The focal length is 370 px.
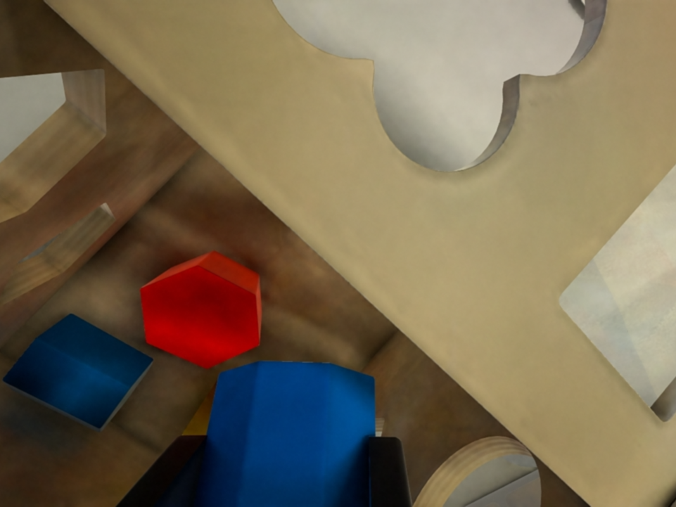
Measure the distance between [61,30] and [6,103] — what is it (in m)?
0.134

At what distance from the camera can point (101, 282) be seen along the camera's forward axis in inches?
6.20

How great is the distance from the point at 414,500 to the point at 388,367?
0.063 meters

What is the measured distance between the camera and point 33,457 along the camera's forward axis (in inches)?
5.11

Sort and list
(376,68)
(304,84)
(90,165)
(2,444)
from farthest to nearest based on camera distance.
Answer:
(376,68) → (2,444) → (90,165) → (304,84)

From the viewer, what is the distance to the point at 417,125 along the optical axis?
0.584 ft

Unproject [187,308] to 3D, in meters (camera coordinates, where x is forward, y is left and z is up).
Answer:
(0.126, 0.049, -0.018)

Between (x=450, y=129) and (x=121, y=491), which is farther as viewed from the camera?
(x=450, y=129)

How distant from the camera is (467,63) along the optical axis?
17.8 cm

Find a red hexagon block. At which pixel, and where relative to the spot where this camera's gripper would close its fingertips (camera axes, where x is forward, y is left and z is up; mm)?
(225,323), offset (42, 27, 25)

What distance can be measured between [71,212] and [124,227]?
0.055 metres

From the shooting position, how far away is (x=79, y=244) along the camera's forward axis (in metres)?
0.141

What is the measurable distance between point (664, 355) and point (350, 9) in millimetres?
203

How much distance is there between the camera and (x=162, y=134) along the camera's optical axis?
111 millimetres

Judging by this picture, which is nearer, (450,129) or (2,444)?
(2,444)

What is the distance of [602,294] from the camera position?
0.514 ft

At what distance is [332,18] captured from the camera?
0.541ft

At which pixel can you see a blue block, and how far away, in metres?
(62, 367), 0.133 metres

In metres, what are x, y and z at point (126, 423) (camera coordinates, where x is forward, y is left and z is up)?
(0.167, 0.090, -0.073)
